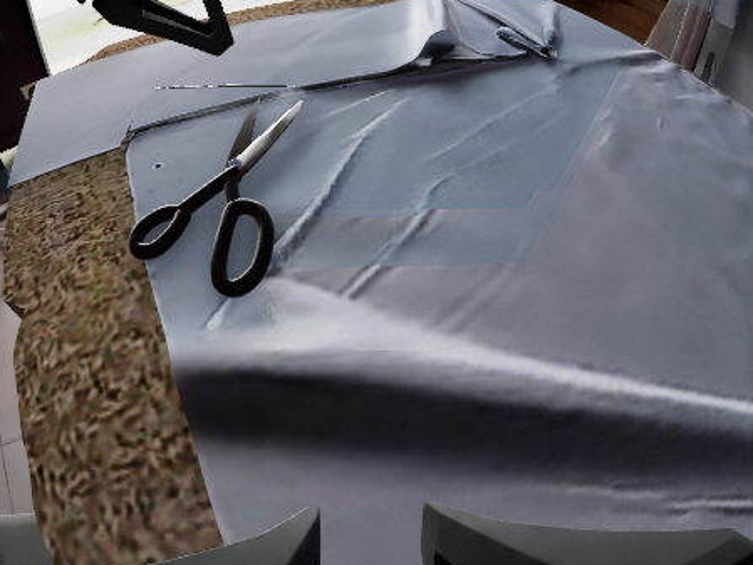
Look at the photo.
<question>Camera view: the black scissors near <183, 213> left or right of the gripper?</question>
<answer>left</answer>
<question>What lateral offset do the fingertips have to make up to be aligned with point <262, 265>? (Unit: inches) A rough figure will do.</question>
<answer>left: 2 inches</answer>
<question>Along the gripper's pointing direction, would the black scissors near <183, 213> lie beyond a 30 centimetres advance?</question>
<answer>no</answer>
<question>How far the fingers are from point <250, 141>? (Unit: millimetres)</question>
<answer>about 351 millimetres</answer>
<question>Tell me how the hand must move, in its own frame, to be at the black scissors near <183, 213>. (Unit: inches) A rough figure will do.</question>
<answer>left: 5 inches, up: 4 inches and forward: 9 inches</answer>
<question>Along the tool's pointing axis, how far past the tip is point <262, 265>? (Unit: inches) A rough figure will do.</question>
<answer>about 8 inches</answer>
